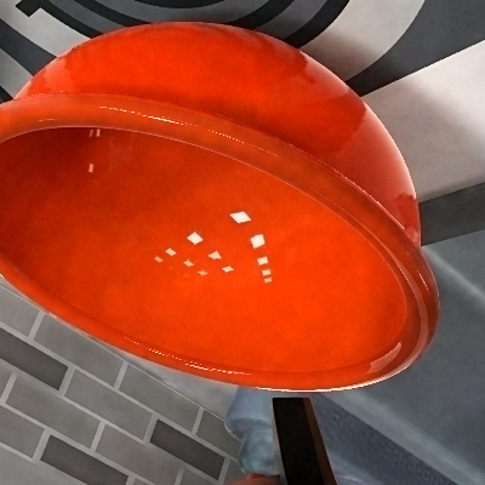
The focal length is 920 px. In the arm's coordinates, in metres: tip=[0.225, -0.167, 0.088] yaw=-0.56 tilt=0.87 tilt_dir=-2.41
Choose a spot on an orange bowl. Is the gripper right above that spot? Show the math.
Orange bowl: pixel (182, 189)
Where the gripper would land: (424, 318)
Error right in the picture ≈ -0.064 m
Error up in the picture ≈ -0.040 m, after correcting for the viewing angle (in raw pixels, the point is above the landing spot)
Picture right, in the arm's axes = (cos(yaw), sin(yaw)) = (cos(-0.56), sin(-0.56)) = (0.847, -0.531)
Picture up, in the arm's axes = (-sin(yaw), cos(yaw)) = (0.531, 0.847)
Move = error right * picture right + error up * picture up = -0.064 * (0.847, -0.531) + (-0.040) * (0.531, 0.847) = (-0.075, 0.000) m
Goal = tip + move = (0.225, -0.167) + (-0.075, 0.000) = (0.150, -0.167) m
Distance to move = sqrt((-0.075)^2 + 0.000^2) = 0.075 m
Lined up (within 0.02 m)? 0.075 >= 0.02, so no
